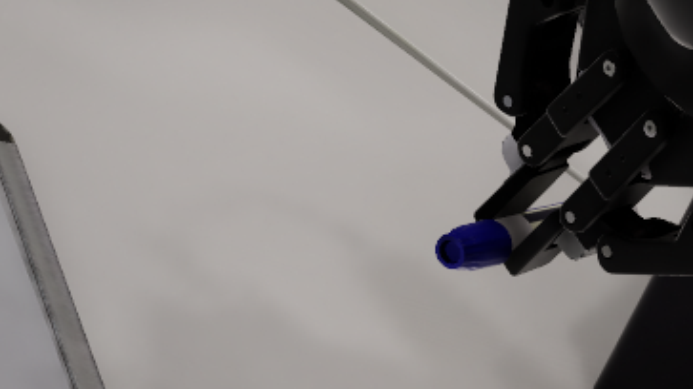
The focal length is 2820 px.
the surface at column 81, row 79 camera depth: 4.2 ft
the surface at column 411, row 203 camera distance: 4.3 ft
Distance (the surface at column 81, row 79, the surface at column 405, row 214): 0.5 ft
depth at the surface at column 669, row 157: 3.1 ft
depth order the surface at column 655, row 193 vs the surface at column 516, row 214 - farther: the surface at column 655, row 193
